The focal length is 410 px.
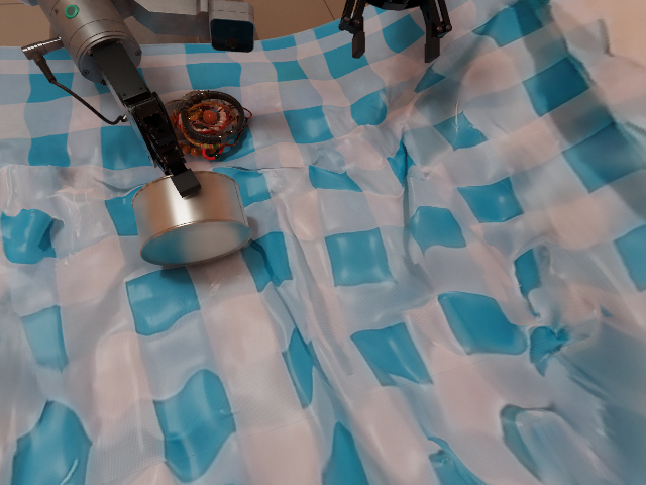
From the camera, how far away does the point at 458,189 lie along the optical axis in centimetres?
49.2

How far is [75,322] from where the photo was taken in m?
0.358

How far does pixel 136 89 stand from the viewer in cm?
34.4

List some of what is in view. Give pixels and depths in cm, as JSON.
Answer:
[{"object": "metal tin", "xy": [208, 219], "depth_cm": 34.4}, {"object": "dark red cord necklace", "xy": [191, 116], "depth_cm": 49.6}, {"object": "dark braided bangle", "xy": [226, 137], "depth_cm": 49.0}]

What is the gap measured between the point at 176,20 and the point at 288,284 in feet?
0.890

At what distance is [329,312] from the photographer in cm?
40.3

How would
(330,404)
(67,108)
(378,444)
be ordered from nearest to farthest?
(378,444)
(330,404)
(67,108)

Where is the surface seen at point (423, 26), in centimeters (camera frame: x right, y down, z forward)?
(14.1, -30.3, 57.9)

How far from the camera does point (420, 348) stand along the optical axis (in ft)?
1.227

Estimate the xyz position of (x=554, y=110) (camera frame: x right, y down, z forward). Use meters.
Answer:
(0.272, -0.155, 0.483)

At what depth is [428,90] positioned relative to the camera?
0.540 meters

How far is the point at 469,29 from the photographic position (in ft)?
1.828

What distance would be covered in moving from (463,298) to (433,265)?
0.145 feet

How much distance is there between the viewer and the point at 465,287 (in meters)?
0.426

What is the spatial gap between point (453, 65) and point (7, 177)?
0.530 meters

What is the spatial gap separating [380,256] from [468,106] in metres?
0.242

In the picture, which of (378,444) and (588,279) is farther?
(588,279)

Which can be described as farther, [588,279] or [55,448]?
[588,279]
